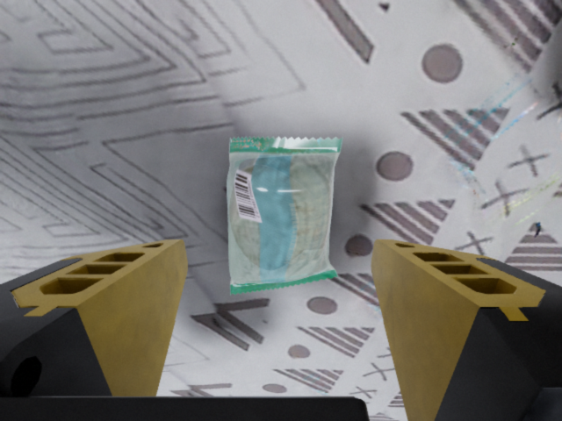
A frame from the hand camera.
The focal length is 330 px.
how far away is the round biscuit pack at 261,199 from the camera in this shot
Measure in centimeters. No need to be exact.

About 13 cm.

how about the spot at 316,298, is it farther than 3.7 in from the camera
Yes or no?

yes

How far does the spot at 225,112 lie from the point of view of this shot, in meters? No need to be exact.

About 0.14 m.

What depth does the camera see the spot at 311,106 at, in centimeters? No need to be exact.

Around 13 cm.

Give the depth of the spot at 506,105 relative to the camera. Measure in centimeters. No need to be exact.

That's 14 cm.

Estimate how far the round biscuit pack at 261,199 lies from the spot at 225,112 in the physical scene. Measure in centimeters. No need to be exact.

Close to 4 cm.

